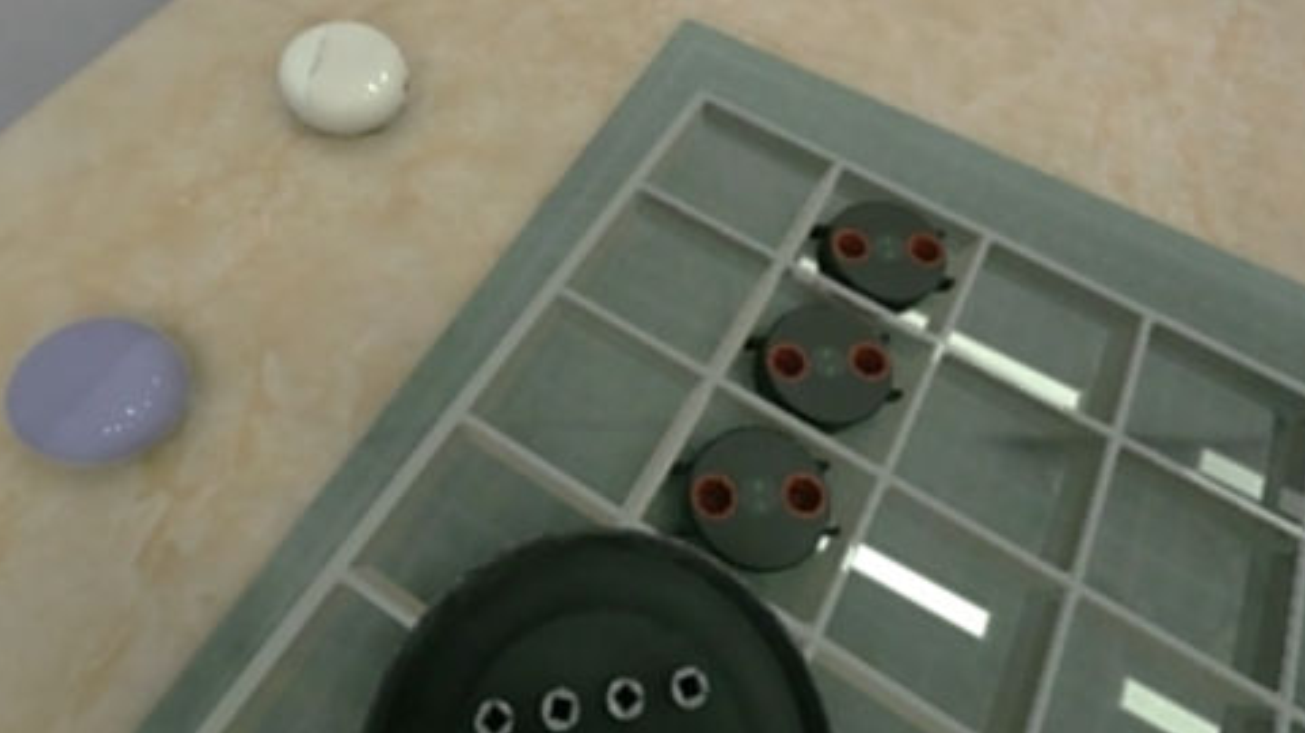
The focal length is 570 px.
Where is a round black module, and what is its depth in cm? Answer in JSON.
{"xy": [733, 519], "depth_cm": 17.3}
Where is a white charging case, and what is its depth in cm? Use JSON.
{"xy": [359, 77], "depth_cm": 22.7}
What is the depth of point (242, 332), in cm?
20.8
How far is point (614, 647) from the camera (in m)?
0.140
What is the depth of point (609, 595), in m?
0.148
